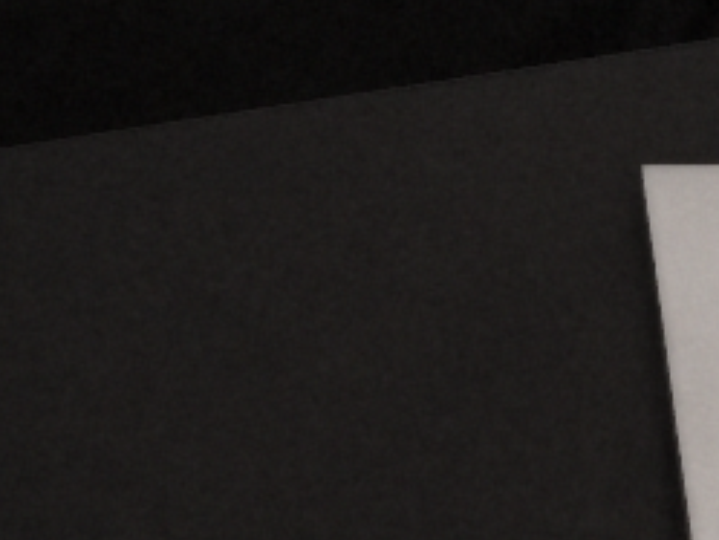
**Question:** Where along the depth axis is the surface at (157, 437), counting from the camera? I need it in meters. Format: JSON
**Answer:** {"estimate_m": 0.300}

**Question:** Where along the depth axis is the surface at (44, 293), counting from the camera? I need it in meters. Format: JSON
**Answer:** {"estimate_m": 0.346}

**Question:** Where along the depth axis is the surface at (327, 428), counting from the camera? I need it in meters. Format: JSON
**Answer:** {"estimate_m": 0.296}

**Question:** Where along the depth axis is the surface at (36, 466), counting from the camera? I need it in meters. Format: JSON
**Answer:** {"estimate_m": 0.298}

**Question:** Where along the depth axis is the surface at (622, 457), counting from the camera? I need it in meters. Format: JSON
**Answer:** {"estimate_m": 0.278}

**Question:** Where along the depth axis is the surface at (70, 411), counting from the camera? I need it in meters. Format: JSON
**Answer:** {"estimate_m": 0.310}

**Question:** Please report the distance between the lens and the surface at (307, 270). I need it in meters. Format: JSON
**Answer:** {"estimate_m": 0.342}

